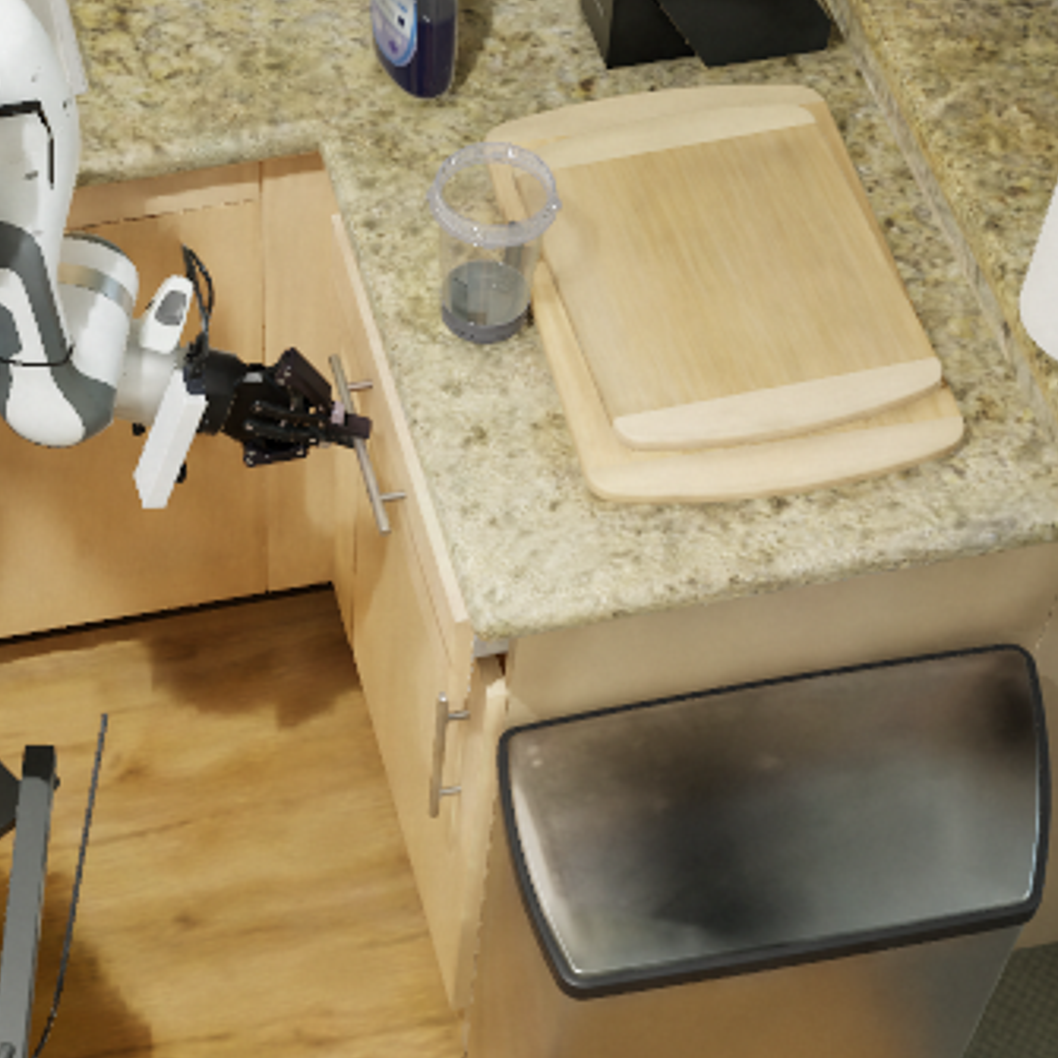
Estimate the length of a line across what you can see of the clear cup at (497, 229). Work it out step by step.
Real span ≈ 16.8 cm
Endpoints: (488, 142), (509, 337)
Span in the image = sqrt((509 - 488)^2 + (337 - 142)^2) = 196 px
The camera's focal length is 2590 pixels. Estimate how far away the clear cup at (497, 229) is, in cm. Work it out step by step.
Distance = focal length * real span / span in the image = 2590 * 16.8 / 196 = 222.0 cm
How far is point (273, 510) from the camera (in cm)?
286.7
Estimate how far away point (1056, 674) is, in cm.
235.2
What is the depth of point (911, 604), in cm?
221.0
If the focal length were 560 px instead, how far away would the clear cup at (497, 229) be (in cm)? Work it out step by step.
Distance = focal length * real span / span in the image = 560 * 16.8 / 196 = 48.0 cm
